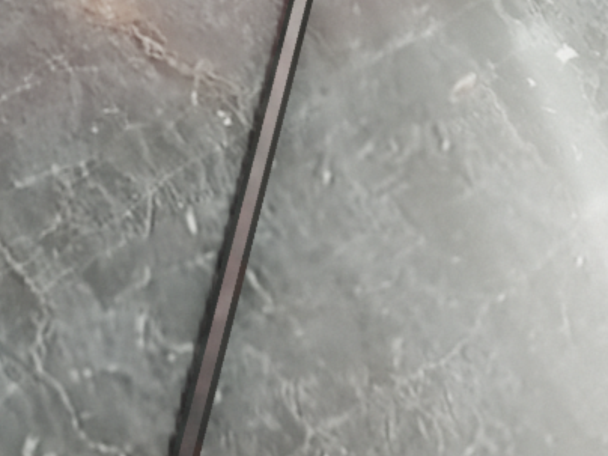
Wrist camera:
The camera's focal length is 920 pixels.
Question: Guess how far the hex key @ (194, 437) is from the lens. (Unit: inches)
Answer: 6.8 in.

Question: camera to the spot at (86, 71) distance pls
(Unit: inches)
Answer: 7.9 in.

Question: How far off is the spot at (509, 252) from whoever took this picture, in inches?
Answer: 7.7 in.

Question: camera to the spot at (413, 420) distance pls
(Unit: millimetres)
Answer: 182 mm.

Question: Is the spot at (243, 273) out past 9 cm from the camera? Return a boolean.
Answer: True

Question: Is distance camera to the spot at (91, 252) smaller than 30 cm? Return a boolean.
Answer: True

